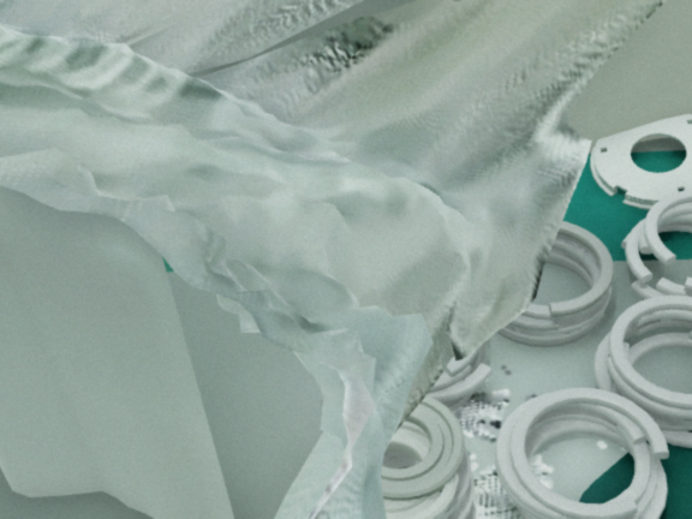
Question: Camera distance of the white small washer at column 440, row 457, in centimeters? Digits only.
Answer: 32.0

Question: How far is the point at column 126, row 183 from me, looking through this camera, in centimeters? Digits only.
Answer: 28.8

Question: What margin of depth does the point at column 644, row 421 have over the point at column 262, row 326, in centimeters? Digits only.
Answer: 10.8

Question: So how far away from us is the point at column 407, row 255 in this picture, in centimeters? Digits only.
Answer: 30.7

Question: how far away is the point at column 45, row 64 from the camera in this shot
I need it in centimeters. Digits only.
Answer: 32.2

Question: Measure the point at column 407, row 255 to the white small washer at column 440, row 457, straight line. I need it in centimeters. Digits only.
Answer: 6.3

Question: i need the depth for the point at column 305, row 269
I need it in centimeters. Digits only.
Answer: 27.2

